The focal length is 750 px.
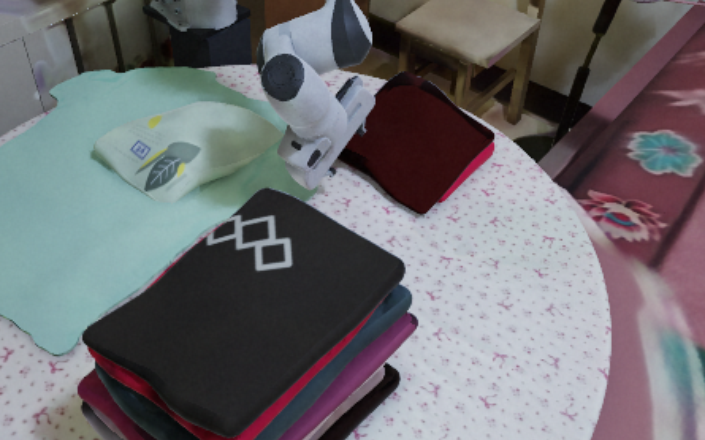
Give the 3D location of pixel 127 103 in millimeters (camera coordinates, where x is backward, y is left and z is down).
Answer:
(-1575, 470, -243)

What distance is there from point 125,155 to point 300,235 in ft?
1.921

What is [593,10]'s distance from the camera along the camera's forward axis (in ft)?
8.282

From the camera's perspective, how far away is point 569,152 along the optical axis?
169.3 centimetres

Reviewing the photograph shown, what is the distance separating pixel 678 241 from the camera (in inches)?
56.87

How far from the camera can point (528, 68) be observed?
2.713 meters

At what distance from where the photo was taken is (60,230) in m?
1.297

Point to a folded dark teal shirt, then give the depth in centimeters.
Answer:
[377, 323], 93.1 centimeters

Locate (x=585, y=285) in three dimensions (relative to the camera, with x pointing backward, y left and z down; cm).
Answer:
(-126.4, -39.4, 11.1)

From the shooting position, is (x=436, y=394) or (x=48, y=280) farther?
(x=48, y=280)

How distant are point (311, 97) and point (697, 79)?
1.216 metres

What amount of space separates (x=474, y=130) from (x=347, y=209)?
1.003ft

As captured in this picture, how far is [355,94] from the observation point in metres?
1.269

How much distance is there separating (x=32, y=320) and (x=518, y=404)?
745 millimetres

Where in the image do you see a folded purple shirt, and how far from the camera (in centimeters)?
[365,361], 93.3 centimeters

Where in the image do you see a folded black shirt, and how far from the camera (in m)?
(230, 292), 0.915 m

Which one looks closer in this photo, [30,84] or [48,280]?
[48,280]

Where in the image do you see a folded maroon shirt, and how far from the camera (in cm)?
(409, 159), 141.3 cm

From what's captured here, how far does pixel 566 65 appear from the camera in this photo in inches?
106.31

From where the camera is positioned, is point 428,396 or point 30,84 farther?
point 30,84

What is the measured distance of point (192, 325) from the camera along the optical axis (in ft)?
2.901

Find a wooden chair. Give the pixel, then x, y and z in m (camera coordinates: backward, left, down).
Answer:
(483, 34), at (-2.488, -0.436, -0.617)
